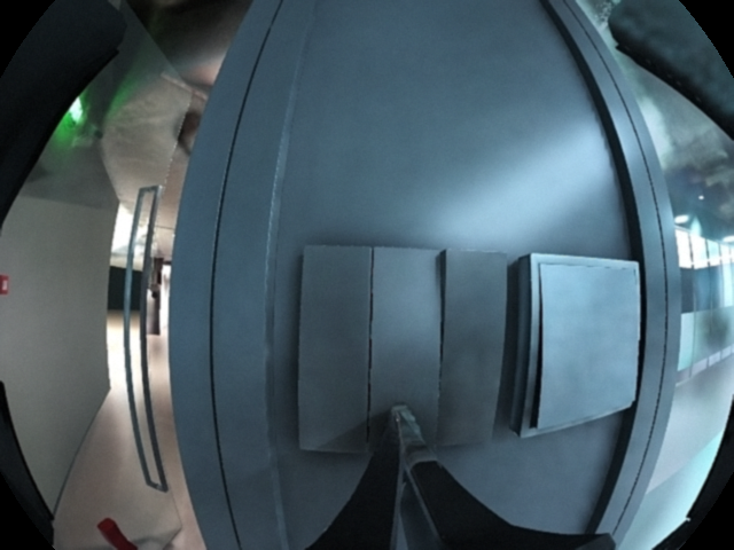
<question>Give the along-axis distance from the fingertip plane to the rocker at (323, 389). (Unit: metres) Reply in plain English.</question>
<answer>That'd be 0.010 metres.</answer>
<question>What is the projected distance from the fingertips to the wide rocker at (599, 315) along the approach direction? (Unit: metres) Reply in plain English.</question>
<answer>The wide rocker at (599, 315) is 0.020 metres ahead.</answer>
<question>How much should the hand move in the plane at right angles to the fingers to point right at the wide rocker at (599, 315)? (Unit: metres) Reply in plain English.</question>
<answer>Slide 0.104 metres right and 0.032 metres up.</answer>
<question>How far left/right, up/down and in/out from the fingertips is the spot at (406, 44)? (Unit: metres) Reply in plain English.</question>
<answer>0.014 metres right, 0.181 metres up and 0.096 metres forward in the gripper frame.</answer>
<question>How big is the sideways gap from the hand to the rocker at (323, 389), and which way? (Unit: metres) Reply in plain English.</question>
<answer>Approximately 0.027 metres left.</answer>
